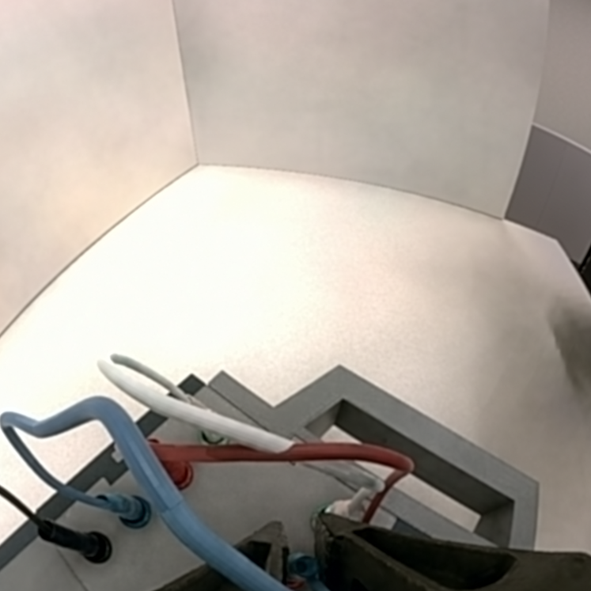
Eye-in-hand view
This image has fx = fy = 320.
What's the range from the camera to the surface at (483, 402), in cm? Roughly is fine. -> Roughly 23 cm
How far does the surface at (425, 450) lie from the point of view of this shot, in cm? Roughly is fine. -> Roughly 12 cm
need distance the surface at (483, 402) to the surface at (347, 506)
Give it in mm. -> Roughly 217 mm
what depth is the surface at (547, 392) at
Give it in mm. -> Roughly 236 mm
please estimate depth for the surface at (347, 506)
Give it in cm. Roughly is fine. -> Roughly 7 cm
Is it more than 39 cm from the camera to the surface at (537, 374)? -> No
